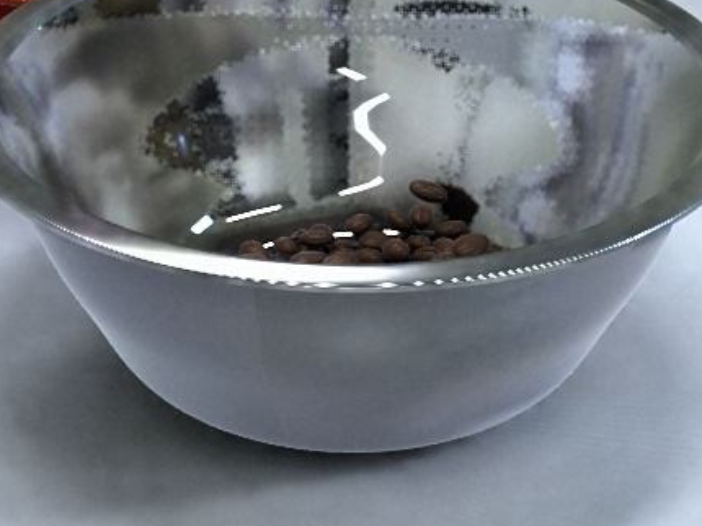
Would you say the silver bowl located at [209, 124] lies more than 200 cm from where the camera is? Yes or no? no
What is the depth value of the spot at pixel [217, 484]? 73.8 cm, roughly.
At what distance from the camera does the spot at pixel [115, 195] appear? Maybe 81.0 cm.
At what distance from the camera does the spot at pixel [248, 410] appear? The depth is 73.0 cm.
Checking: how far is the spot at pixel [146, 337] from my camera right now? About 72.2 cm from the camera.
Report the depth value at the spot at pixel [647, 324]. The depth is 80.5 cm.
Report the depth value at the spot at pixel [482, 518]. Somewhere near 72.6 cm.
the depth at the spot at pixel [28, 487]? Maybe 73.6 cm.
